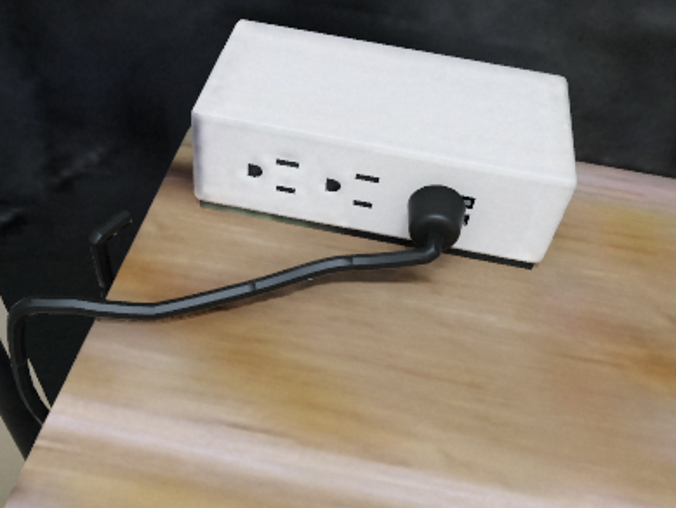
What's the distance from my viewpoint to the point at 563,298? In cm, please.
28.5 cm
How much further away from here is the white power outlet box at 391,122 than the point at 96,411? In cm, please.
3.8 cm
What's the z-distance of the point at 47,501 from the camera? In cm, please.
21.1 cm
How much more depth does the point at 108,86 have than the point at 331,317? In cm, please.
8.8 cm
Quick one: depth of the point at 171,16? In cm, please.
33.1 cm
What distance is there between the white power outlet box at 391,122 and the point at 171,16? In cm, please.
12.7 cm
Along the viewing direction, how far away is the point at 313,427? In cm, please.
23.7 cm
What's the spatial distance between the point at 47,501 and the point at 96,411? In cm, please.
3.1 cm
